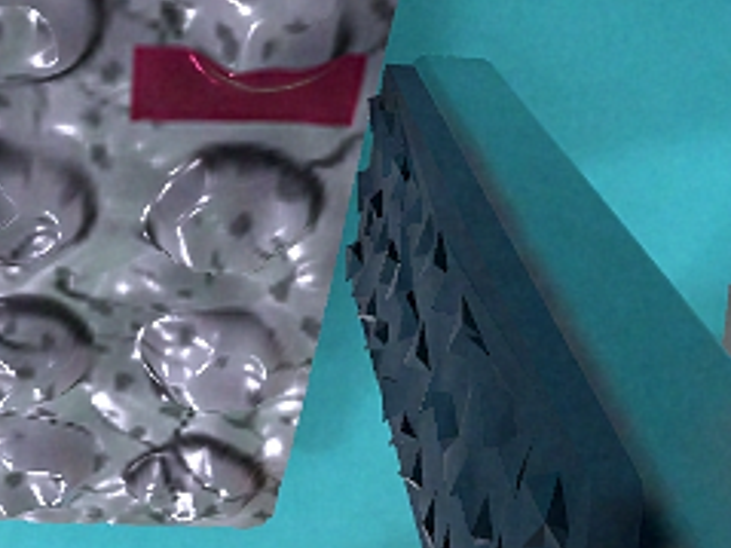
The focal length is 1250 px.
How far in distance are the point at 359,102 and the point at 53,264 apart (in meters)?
0.030

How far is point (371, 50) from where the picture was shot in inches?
3.60

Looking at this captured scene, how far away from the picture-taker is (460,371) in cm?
6.6

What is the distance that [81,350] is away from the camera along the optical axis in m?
0.112

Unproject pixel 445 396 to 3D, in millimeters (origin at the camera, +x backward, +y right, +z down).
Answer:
(-67, 4, 6)

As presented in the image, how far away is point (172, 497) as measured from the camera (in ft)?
0.417

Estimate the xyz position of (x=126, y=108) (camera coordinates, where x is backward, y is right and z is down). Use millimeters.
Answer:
(-92, -18, -12)

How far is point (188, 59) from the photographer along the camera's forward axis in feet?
0.294

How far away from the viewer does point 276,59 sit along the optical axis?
88 mm

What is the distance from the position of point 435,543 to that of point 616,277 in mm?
17

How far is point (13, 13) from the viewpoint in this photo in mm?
82

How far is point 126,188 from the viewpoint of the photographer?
0.097 m
